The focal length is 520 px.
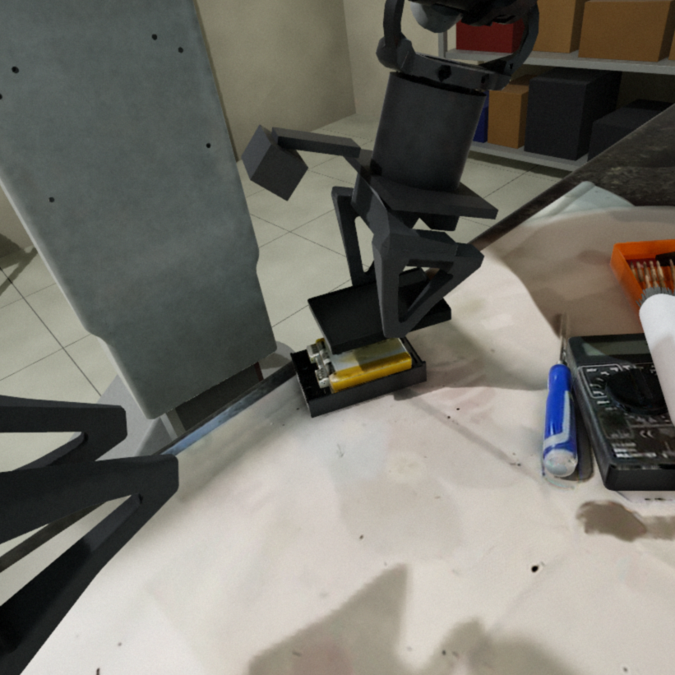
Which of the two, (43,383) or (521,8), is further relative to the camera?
(43,383)

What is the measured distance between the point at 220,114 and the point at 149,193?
0.306 feet

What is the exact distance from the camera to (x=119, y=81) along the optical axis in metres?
0.400

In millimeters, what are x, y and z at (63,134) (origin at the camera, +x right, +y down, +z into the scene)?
(-206, -153, 394)

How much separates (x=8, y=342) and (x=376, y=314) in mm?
1949

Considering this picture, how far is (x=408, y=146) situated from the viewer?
0.956ft

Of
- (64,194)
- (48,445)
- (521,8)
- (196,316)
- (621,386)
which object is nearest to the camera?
(521,8)

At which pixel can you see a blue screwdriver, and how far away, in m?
[557, 406], 0.335 m

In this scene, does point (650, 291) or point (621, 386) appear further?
point (650, 291)

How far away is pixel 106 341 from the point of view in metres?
0.491

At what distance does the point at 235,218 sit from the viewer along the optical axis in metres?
0.509

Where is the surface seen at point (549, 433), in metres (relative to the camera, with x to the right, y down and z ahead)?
(0.131, 0.059, 0.322)

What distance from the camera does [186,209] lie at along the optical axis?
47.6 centimetres

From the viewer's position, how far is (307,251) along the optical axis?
2.109 metres

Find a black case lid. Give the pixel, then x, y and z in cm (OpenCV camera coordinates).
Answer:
[351, 306], at (1.0, -2.3, 38.2)

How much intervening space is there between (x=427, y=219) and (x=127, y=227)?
26.8 cm

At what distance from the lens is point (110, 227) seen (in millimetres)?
444

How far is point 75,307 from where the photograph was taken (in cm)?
46.1

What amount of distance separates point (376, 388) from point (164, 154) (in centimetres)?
26.6
